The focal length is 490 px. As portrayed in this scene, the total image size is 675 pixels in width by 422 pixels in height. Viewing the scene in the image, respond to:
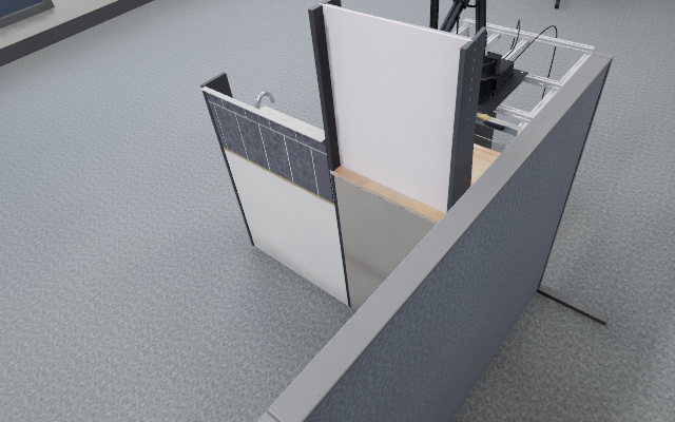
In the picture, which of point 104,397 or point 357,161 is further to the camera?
point 104,397

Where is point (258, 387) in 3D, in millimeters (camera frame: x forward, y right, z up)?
(1482, -238, -536)

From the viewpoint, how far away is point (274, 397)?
4.776 ft

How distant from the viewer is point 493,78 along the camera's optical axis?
134.4 centimetres

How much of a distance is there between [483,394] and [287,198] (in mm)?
808

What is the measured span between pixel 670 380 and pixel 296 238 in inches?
45.92

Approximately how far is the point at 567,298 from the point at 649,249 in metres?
0.40

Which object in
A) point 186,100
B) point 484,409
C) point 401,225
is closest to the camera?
point 401,225

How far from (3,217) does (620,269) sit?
2504 mm

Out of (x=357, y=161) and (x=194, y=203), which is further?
(x=194, y=203)

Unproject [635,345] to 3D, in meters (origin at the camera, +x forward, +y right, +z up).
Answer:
(1.465, 0.894, -0.403)

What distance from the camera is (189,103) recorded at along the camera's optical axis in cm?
272.6

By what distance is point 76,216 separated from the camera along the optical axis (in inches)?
83.78

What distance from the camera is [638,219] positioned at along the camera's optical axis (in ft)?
5.96

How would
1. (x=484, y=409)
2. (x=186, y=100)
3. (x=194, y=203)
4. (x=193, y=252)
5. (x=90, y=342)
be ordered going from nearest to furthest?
(x=484, y=409)
(x=90, y=342)
(x=193, y=252)
(x=194, y=203)
(x=186, y=100)

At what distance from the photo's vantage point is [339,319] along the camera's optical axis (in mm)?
1629

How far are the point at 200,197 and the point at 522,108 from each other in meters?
1.59

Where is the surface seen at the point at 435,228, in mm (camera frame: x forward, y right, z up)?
(750, 150, -27)

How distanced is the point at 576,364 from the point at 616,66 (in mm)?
1837

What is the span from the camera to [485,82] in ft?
4.41

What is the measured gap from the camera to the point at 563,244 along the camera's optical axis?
1767mm

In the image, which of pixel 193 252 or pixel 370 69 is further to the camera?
pixel 193 252

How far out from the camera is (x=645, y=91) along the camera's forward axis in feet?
7.87
